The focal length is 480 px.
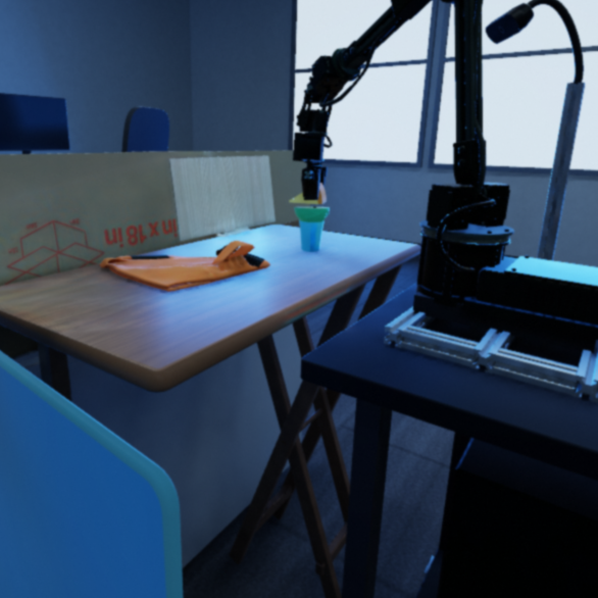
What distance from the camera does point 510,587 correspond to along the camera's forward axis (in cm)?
76.6

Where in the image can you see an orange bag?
[153, 267]

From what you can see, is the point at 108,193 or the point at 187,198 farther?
the point at 187,198

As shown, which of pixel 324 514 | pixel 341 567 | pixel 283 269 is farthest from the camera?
pixel 324 514

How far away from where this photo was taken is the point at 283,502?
120.7cm

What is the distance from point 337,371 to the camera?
466 millimetres

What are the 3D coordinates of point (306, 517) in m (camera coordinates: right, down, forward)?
(0.013, 0.447, 1.016)

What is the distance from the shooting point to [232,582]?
3.628ft

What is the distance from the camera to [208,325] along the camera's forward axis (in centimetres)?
49.8

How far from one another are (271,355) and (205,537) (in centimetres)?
49.1

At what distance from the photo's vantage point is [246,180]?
1008 millimetres

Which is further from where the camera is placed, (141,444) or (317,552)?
(317,552)

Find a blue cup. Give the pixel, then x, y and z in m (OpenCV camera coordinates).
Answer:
(311, 235), at (0.020, -0.110, 0.819)

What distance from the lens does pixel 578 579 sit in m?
0.71

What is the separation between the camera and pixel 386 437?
1.600ft

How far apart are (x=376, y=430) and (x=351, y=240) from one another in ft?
1.75

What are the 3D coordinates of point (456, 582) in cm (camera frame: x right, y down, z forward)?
(24.9, 45.2, 81.5)

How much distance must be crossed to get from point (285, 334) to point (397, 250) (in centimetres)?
46.7

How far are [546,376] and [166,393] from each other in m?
0.67
